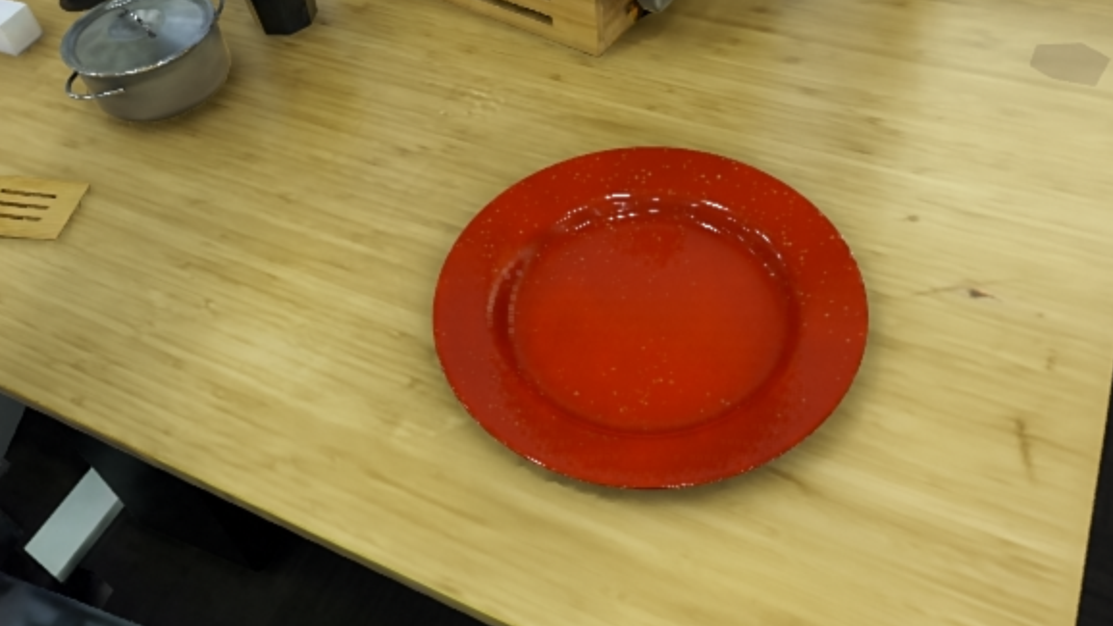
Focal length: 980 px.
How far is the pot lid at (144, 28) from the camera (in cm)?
73.5
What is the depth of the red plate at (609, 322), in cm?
57.4
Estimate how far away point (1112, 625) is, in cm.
124.6
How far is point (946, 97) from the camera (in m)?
0.70
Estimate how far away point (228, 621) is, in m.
1.37
